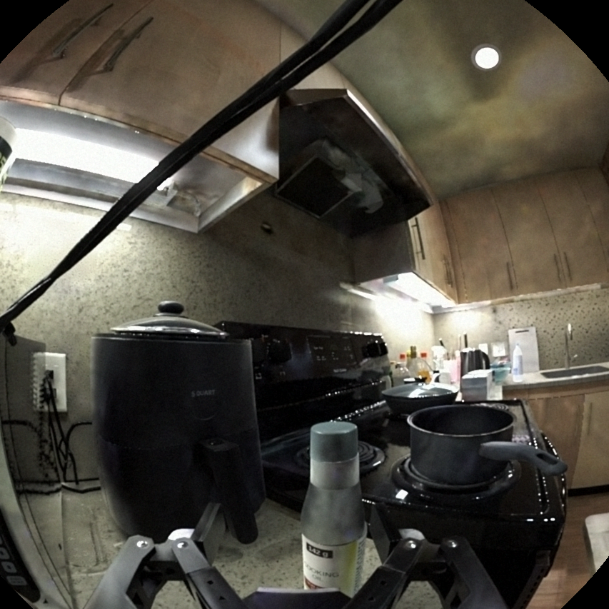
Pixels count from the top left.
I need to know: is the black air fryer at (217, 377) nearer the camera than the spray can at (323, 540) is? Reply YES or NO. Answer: NO
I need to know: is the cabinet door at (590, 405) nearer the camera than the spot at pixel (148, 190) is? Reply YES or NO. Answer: NO
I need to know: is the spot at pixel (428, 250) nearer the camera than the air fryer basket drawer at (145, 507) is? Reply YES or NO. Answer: NO
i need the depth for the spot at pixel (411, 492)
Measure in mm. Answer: 298 mm
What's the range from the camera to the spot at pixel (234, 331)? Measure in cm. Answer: 55.8 cm
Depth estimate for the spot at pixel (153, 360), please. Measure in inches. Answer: 10.8 in
